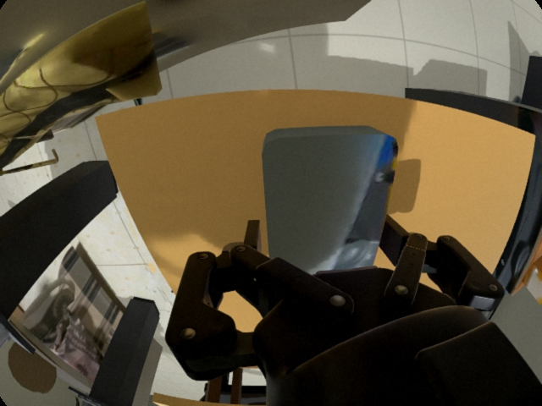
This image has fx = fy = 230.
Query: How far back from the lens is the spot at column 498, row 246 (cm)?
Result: Around 19 cm.
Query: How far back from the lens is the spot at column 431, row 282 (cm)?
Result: Around 21 cm.
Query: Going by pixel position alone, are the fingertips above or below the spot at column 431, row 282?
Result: In the image, the fingertips are above the spot at column 431, row 282.
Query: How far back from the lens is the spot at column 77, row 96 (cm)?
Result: Around 14 cm.
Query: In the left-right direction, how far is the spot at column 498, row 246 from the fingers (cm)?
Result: 27 cm to the right to line up with the spot at column 498, row 246.
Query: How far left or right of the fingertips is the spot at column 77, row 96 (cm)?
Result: From here, 21 cm to the left.
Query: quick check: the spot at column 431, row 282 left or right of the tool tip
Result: Right, as far as I can tell.
